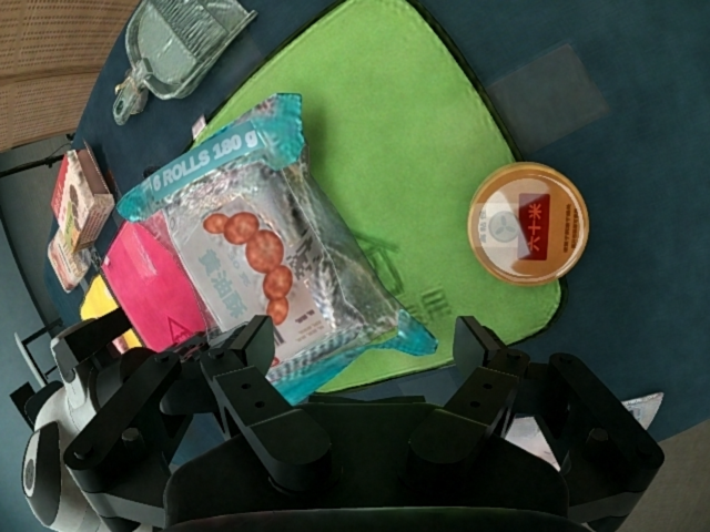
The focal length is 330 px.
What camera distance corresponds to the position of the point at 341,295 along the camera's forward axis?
23.8 centimetres

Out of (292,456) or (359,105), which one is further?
(359,105)

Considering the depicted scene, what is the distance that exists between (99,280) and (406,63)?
599 millimetres

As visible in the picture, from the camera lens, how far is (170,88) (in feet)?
0.881

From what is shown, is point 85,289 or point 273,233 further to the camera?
point 85,289

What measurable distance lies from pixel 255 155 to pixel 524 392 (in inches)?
7.97

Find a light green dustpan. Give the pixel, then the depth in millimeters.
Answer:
(160, 30), 230 millimeters

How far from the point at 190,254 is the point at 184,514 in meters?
0.201

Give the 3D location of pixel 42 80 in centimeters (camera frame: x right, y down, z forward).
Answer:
(-98.9, -58.8, 60.3)

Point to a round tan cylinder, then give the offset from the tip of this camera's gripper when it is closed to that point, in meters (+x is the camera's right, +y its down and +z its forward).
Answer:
(544, 211), offset (0.107, -0.063, 0.023)

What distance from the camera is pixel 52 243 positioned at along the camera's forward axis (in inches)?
19.99

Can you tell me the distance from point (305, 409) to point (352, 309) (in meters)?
0.168

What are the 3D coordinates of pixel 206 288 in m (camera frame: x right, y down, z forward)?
(-0.105, 0.016, 0.221)

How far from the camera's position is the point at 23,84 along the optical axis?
549 millimetres

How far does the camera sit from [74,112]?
900mm

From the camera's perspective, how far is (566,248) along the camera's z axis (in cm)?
17.6

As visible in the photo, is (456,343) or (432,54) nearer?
(456,343)

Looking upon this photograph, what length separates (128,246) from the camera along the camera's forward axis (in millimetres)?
394

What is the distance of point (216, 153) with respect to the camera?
0.693 ft
